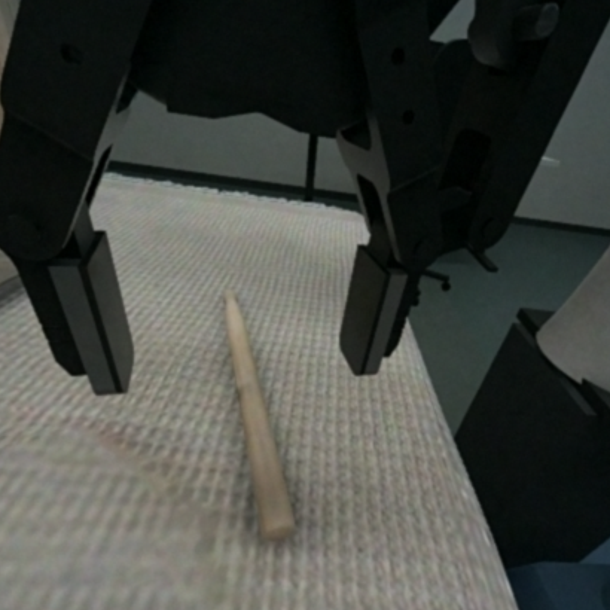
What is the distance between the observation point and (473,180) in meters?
0.109

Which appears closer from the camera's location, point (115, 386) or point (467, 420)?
point (115, 386)

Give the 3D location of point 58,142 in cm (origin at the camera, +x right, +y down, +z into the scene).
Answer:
(-3.9, -2.4, 6.7)

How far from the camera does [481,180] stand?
9.1 cm

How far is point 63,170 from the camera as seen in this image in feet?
0.228

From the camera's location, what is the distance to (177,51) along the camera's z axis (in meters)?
0.067

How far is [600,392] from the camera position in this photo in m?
0.253

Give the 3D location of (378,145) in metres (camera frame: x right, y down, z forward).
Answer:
(0.015, -0.029, 0.076)

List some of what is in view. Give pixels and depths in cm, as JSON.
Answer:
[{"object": "wooden drumstick", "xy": [262, 438], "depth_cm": 18.3}]

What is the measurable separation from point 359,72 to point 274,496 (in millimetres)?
156

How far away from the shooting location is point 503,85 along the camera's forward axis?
0.087 meters

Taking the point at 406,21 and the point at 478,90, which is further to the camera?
the point at 478,90

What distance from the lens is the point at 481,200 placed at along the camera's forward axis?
0.090 metres

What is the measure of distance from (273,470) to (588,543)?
424 millimetres

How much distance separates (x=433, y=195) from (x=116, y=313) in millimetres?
84

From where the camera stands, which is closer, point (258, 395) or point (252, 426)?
point (252, 426)

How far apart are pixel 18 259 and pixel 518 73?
0.364 ft

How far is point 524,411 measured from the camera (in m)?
0.318
